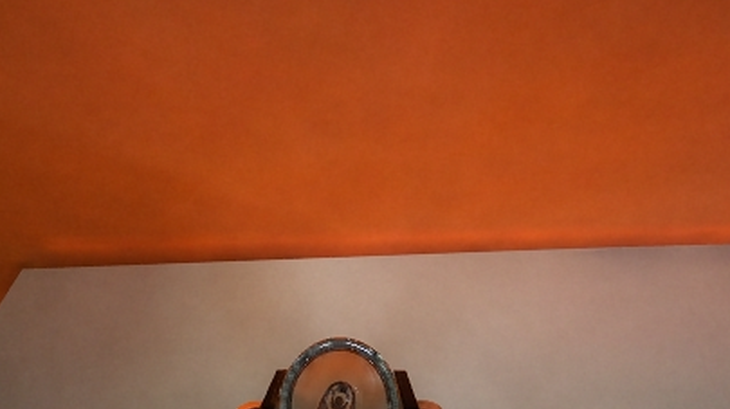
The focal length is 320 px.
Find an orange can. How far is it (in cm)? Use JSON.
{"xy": [318, 391], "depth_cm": 14.5}
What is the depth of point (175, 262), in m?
0.32
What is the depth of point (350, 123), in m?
0.18
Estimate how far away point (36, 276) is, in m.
0.30
